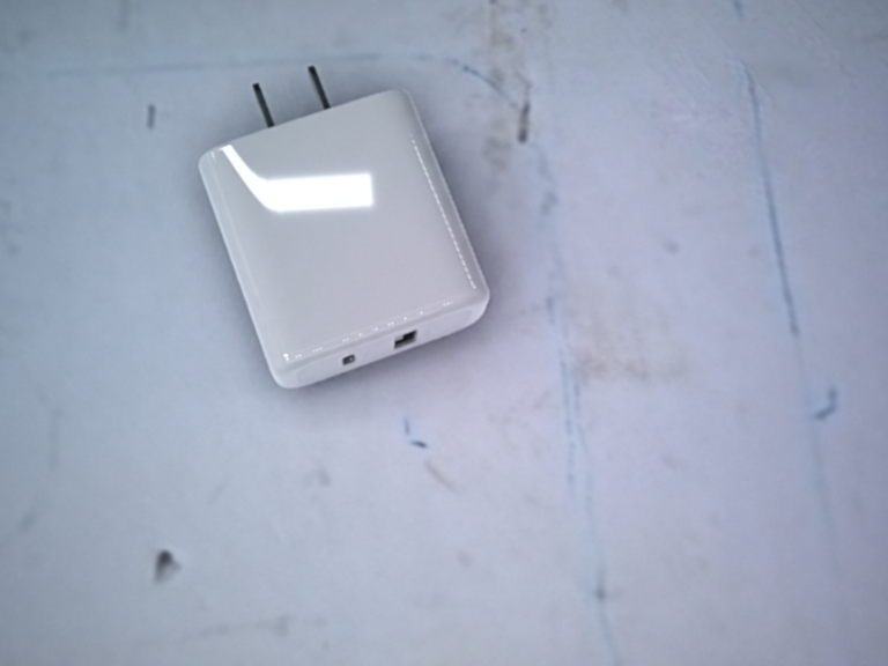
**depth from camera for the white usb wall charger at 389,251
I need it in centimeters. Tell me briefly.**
The camera is separated from the white usb wall charger at 389,251 by 20.6 cm.

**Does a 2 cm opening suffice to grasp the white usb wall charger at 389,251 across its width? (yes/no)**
no

